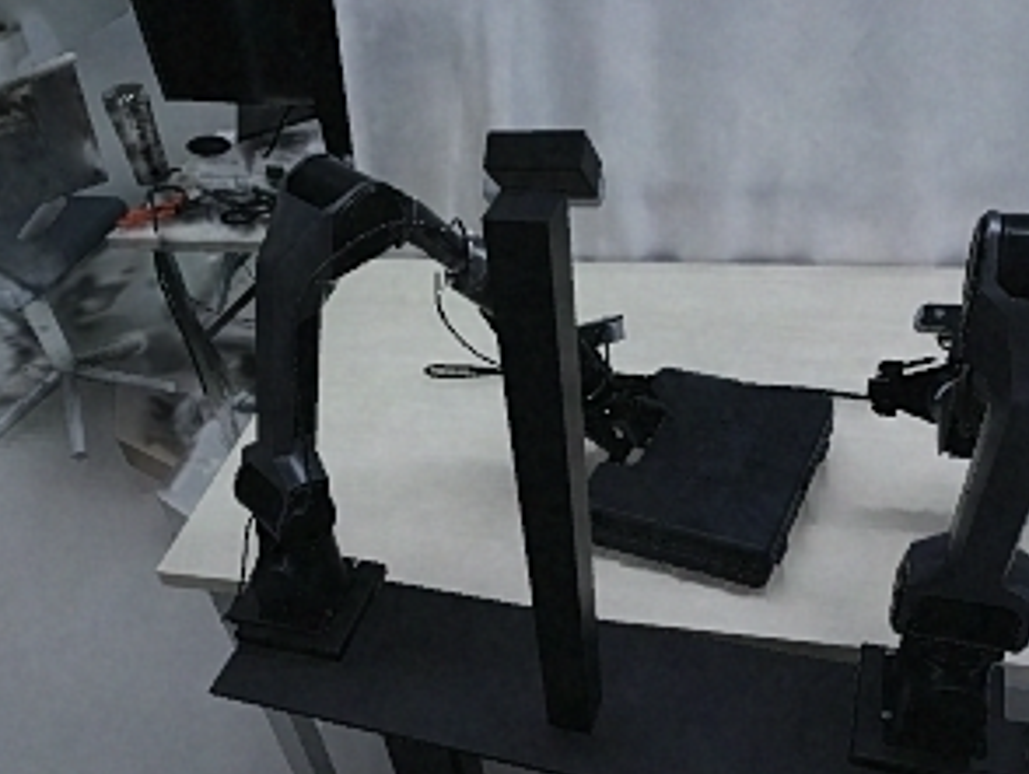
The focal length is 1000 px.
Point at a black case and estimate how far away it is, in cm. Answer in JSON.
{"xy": [708, 481], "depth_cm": 106.0}
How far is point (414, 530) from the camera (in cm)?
114.7
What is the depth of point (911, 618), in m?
0.769
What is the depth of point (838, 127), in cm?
131.1
